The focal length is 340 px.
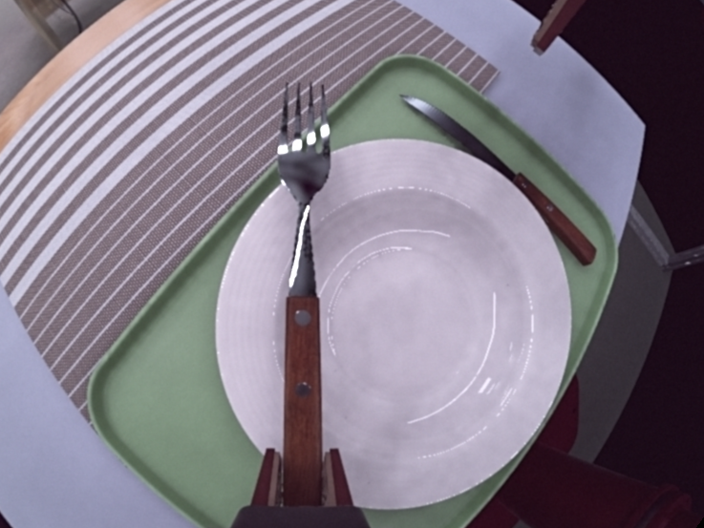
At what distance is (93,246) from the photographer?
19.0cm

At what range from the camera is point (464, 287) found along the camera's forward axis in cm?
21.3

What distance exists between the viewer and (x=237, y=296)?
163mm

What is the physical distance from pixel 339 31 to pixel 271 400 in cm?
29.0

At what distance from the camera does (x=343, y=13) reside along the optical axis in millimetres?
254

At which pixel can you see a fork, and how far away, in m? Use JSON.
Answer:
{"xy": [305, 312], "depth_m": 0.122}

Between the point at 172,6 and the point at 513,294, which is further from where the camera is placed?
the point at 172,6

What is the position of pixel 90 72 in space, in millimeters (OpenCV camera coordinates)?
(-242, -179, 211)

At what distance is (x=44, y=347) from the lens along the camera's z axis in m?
0.170

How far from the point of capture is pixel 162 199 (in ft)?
0.666

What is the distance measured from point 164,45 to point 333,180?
22.1 cm

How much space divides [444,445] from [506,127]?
0.779 feet

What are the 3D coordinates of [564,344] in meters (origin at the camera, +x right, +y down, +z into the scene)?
(0.138, 0.053, 0.186)

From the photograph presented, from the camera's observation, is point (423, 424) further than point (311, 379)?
Yes

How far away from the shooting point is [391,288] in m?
0.205

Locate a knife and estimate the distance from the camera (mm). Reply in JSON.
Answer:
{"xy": [585, 251], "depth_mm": 229}

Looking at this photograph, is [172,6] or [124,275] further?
[172,6]

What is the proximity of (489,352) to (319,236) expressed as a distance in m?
0.132

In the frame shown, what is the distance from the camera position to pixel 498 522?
0.620 m
